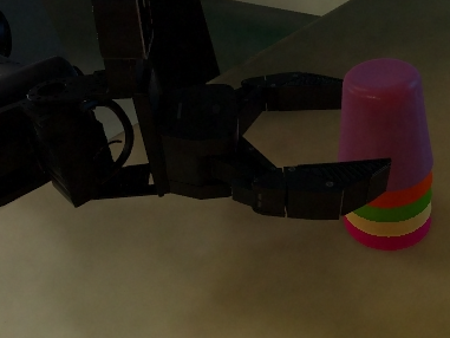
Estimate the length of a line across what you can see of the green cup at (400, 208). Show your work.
Actual size ≈ 5.7 cm
Edge pixels: (364, 218), (429, 200)
Apparent size = √((429 - 364)² + (218 - 200)²) = 67 px
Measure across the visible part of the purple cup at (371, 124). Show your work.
Actual size ≈ 6.5 cm
Edge pixels: (340, 124), (427, 124)
Apparent size = 427 - 340 = 87 px
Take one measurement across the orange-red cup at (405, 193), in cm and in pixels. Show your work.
Actual size ≈ 5.1 cm
Edge pixels: (377, 206), (432, 182)
Apparent size = √((432 - 377)² + (206 - 182)²) = 60 px
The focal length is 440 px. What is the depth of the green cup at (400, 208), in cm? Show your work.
Distance from the camera = focal length × actual size / apparent size = 440 × 5.7 / 67 = 37.4 cm
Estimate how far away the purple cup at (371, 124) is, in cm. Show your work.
Distance from the camera = focal length × actual size / apparent size = 440 × 6.5 / 87 = 32.9 cm
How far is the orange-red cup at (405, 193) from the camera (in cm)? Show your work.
Distance from the camera = focal length × actual size / apparent size = 440 × 5.1 / 60 = 37.4 cm
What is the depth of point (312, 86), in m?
0.393
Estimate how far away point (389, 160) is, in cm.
30.3
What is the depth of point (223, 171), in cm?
31.6
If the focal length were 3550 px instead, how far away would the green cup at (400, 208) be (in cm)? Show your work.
Distance from the camera = focal length × actual size / apparent size = 3550 × 5.7 / 67 = 302.0 cm
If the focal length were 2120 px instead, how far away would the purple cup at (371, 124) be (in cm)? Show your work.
Distance from the camera = focal length × actual size / apparent size = 2120 × 6.5 / 87 = 158.4 cm
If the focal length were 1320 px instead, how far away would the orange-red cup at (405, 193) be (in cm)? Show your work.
Distance from the camera = focal length × actual size / apparent size = 1320 × 5.1 / 60 = 112.2 cm
